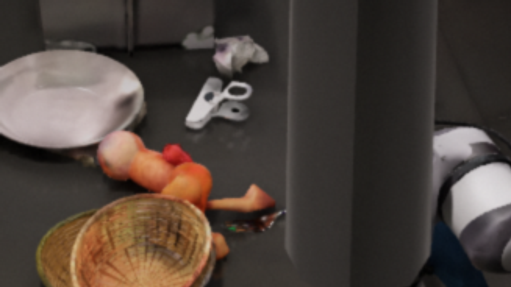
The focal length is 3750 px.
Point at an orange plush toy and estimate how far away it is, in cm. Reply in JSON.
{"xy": [127, 153], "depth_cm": 468.4}
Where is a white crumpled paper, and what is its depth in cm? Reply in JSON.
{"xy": [246, 47], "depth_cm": 490.5}
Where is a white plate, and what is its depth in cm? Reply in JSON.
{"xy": [67, 109], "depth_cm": 484.2}
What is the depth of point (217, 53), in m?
4.886
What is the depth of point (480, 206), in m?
4.127
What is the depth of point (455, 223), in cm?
415.3
